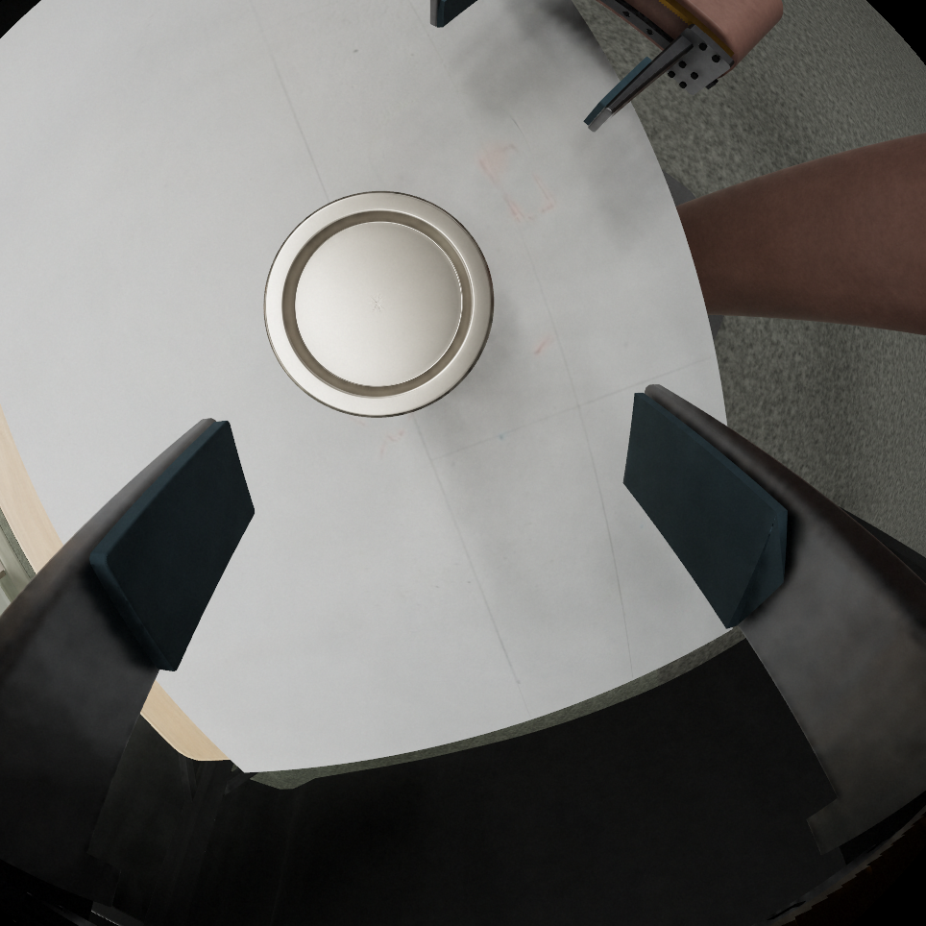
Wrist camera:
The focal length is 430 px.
Query: how much sideways and how much vertical for the gripper to target the silver metal jar lid
Report lengths in cm. Leave out the unit. Use signs: + is right and down.
Result: -2.5, -3.0
Query: How far left/right must the TCP travel to sit in line with point (182,233)? Report lengths in cm. Leave out the unit. Use signs: + is right.
Result: -14.2
Query: For point (182,233), give the up-or-down offset from the gripper's boresight in the wrist image. Report lengths in cm. Leave out the unit. Use signs: + is down.
Result: -6.3
Query: which way to nudge the arm for point (369,51), left or right
Result: left
